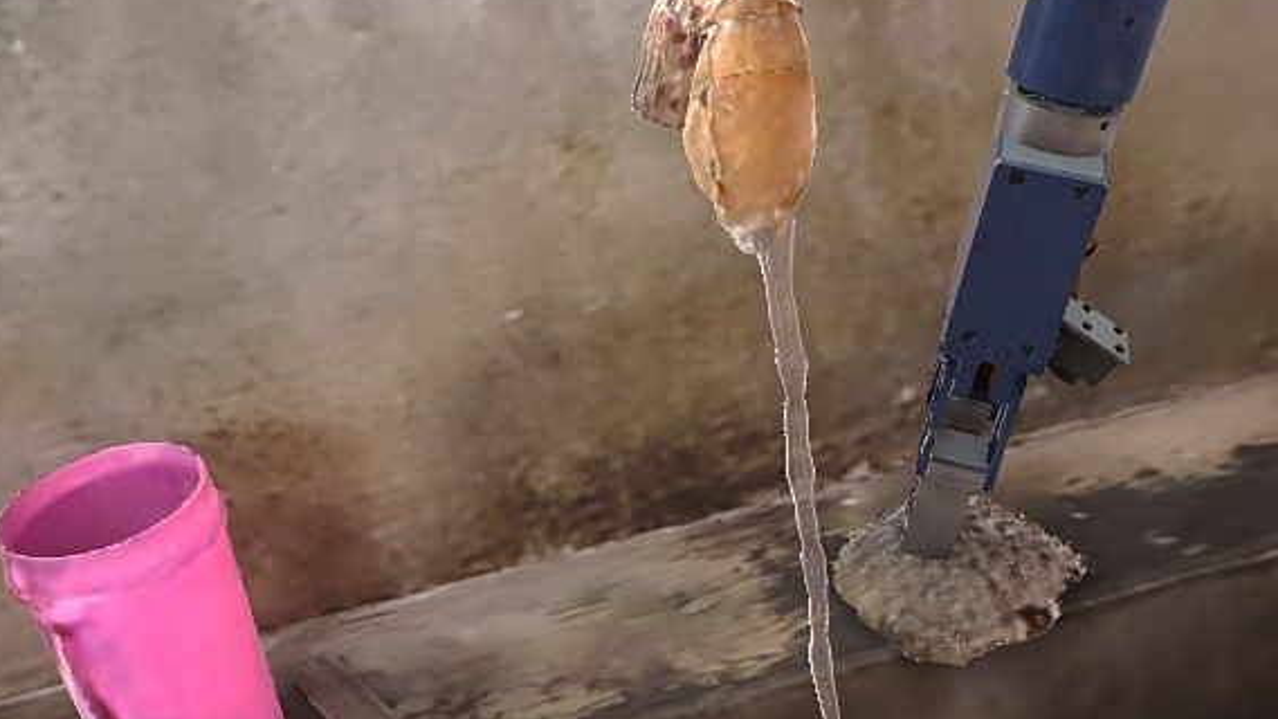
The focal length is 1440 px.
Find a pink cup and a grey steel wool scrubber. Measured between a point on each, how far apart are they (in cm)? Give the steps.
Pink cup: at (135, 567), depth ≈ 55.8 cm
Grey steel wool scrubber: at (975, 614), depth ≈ 62.0 cm
Offset in the image plane ≈ 34.5 cm
Depth offset = 62.0 − 55.8 = 6.2 cm
Straight-line distance = √(offset in the image plane² + depth offset²) = √(34.5² + 6.2²) = 35.1 cm
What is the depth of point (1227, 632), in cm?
66.0
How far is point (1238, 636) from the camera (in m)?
0.662
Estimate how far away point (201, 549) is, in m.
0.576
